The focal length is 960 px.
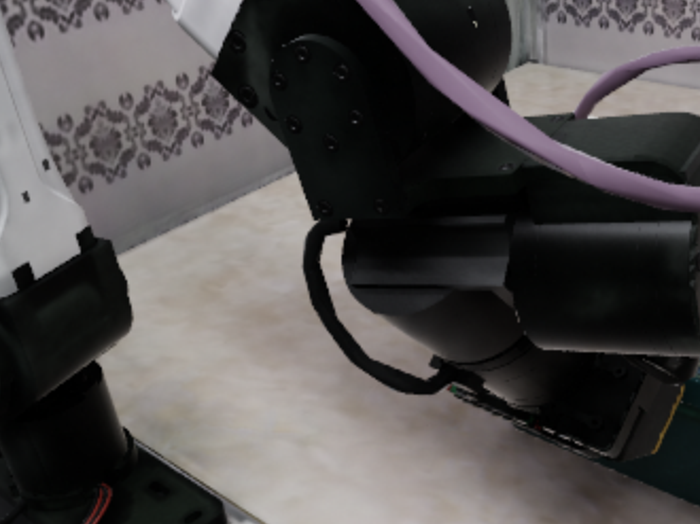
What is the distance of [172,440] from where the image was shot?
595 mm

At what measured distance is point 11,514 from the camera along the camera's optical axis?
533 millimetres

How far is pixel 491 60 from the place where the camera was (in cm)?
31.1

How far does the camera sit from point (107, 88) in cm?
87.5

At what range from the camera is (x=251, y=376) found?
645mm

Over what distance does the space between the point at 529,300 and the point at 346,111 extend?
3.06 inches

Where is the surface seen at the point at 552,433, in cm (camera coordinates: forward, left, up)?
(39.3, -8.5, -7.2)

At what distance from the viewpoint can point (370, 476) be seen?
53.5 cm

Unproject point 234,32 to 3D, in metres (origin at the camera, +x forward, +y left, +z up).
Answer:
(0.300, 0.033, 0.067)

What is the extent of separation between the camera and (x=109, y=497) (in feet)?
1.684

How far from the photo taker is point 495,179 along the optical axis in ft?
0.921

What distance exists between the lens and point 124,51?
0.878 metres

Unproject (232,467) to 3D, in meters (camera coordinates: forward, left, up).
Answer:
(0.562, 0.068, -0.120)
